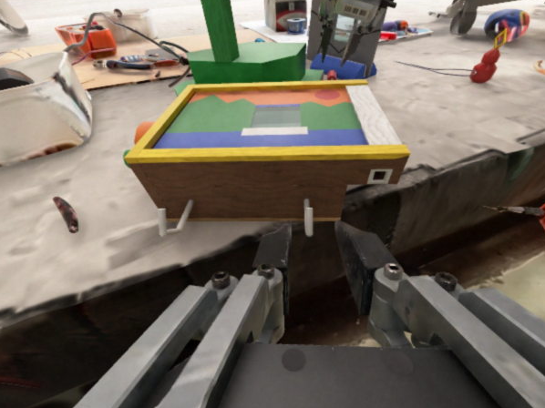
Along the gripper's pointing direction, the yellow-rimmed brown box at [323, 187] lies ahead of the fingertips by 31 millimetres.
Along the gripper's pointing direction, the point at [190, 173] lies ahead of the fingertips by 25 millimetres.
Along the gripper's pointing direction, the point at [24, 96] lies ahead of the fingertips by 116 millimetres.
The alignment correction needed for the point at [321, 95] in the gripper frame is 13 millimetres to the right and 84 millimetres up.
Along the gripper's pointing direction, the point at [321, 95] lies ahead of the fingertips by 117 millimetres.
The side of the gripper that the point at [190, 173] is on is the left.
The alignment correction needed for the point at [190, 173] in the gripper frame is 82 millimetres to the left and 25 millimetres up.
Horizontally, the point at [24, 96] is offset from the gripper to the left.
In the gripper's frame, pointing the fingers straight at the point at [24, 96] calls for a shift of 281 millimetres to the left and 85 millimetres up.
